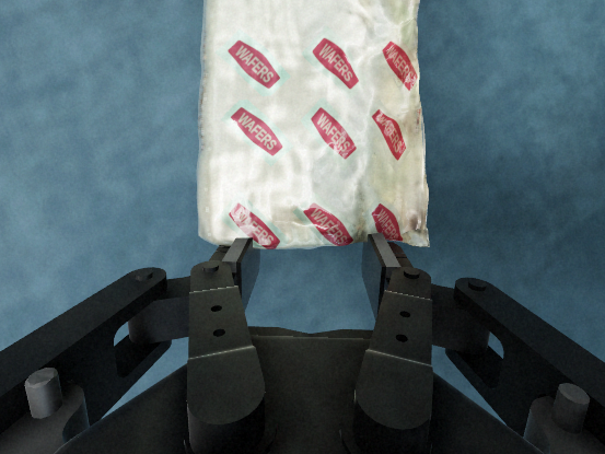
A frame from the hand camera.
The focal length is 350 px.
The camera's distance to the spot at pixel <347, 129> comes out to 13.4cm.
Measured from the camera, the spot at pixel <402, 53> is 13.5cm away.
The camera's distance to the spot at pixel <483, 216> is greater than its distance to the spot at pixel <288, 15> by 8.0cm.
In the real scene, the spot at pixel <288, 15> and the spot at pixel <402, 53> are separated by 4.8cm, point to point.
